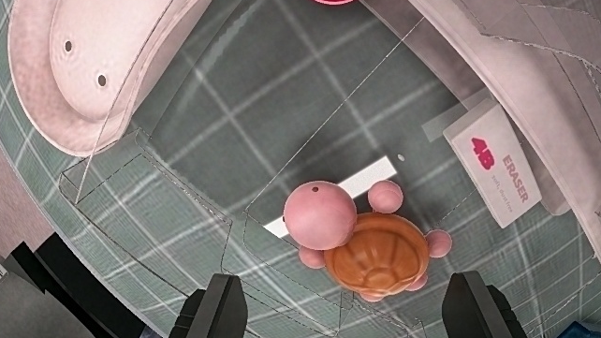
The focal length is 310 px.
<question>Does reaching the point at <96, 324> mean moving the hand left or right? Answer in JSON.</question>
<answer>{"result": "left"}</answer>
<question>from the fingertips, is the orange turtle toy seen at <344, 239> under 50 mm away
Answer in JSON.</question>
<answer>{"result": true}</answer>
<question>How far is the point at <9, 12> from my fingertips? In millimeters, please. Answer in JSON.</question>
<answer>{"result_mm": 250}</answer>
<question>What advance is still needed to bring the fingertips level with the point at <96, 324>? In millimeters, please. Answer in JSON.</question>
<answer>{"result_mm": 68}</answer>
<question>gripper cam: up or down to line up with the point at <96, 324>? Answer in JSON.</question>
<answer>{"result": "down"}</answer>
